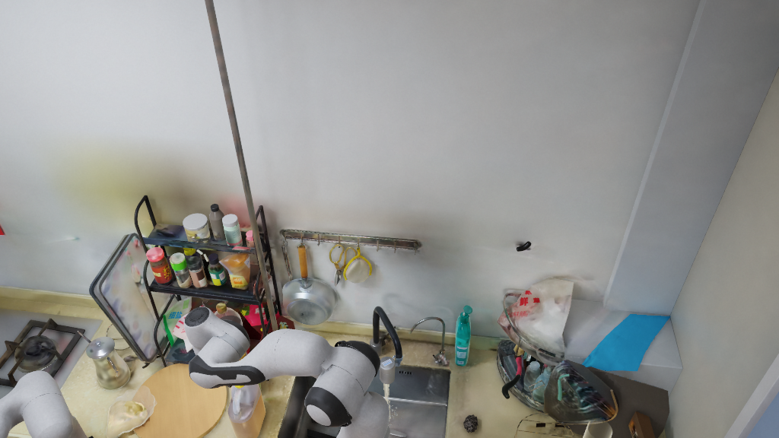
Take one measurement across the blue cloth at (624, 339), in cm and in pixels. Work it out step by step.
True span ≈ 12.3 cm
Edge pixels: (613, 329), (643, 356)
Span in pixels = sqrt((643 - 613)^2 + (356 - 329)^2) = 40 px
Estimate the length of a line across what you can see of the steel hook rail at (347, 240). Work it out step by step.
True span ≈ 45.9 cm
Edge pixels: (283, 235), (418, 247)
Span in pixels = sqrt((418 - 283)^2 + (247 - 235)^2) = 136 px
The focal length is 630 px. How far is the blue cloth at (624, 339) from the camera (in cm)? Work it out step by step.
Depth = focal length * true span / span in pixels = 630 * 12.3 / 40 = 193.7 cm
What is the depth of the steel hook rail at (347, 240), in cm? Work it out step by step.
Depth = focal length * true span / span in pixels = 630 * 45.9 / 136 = 212.6 cm
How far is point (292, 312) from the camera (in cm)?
227.3
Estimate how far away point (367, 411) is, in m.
1.466
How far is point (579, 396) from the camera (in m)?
1.931
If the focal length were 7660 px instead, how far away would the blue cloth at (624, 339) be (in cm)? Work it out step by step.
Depth = focal length * true span / span in pixels = 7660 * 12.3 / 40 = 2355.4 cm
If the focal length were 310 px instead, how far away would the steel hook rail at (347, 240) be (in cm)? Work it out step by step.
Depth = focal length * true span / span in pixels = 310 * 45.9 / 136 = 104.6 cm
